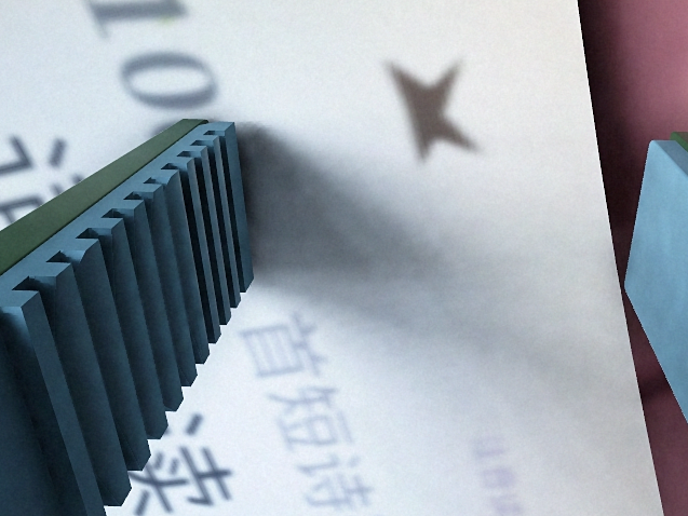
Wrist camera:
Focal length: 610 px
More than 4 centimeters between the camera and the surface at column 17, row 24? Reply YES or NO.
YES
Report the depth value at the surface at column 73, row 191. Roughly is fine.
6 centimeters
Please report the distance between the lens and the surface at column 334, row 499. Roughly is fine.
11 centimeters
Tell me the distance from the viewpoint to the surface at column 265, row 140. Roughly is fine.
9 centimeters
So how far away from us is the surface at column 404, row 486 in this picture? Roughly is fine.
11 centimeters
